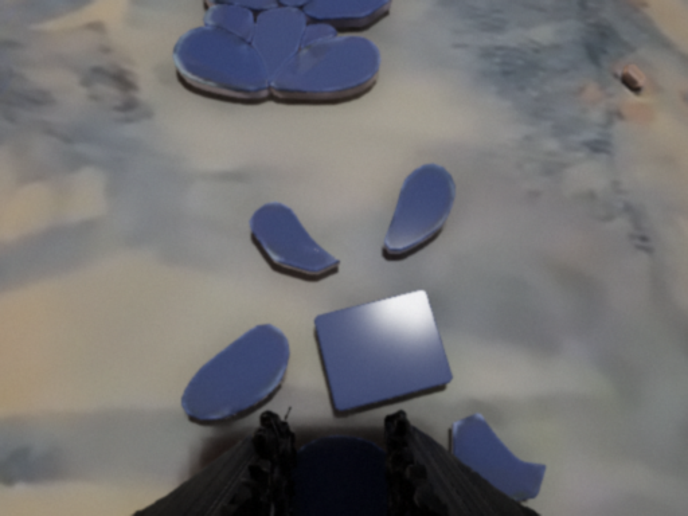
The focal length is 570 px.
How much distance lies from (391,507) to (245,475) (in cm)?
2.5

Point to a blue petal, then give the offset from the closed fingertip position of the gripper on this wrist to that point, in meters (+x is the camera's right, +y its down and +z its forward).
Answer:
(438, 192), offset (0.020, -0.045, 0.025)

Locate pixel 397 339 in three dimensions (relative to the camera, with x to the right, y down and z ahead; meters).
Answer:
(0.010, 0.015, 0.105)

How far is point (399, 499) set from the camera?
0.07 m

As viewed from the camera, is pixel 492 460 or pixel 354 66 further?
pixel 354 66

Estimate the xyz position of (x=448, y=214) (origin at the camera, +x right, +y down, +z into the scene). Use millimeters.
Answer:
(21, -9, 113)

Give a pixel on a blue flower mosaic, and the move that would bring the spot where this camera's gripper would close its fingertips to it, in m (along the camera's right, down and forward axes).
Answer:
(285, 24), offset (-0.012, -0.083, 0.037)

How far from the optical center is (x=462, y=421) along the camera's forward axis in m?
0.10

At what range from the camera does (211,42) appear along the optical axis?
12.6 cm

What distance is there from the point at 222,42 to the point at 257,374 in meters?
0.07

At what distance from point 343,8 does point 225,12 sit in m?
0.03

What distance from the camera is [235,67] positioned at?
0.12 m

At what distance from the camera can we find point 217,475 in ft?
0.20

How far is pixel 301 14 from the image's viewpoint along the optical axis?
0.13 metres

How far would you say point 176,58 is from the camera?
125 mm

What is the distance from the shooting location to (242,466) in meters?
0.06

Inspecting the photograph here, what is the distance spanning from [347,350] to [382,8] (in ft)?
0.26

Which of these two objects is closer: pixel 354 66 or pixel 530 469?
pixel 530 469

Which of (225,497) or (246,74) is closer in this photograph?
(225,497)
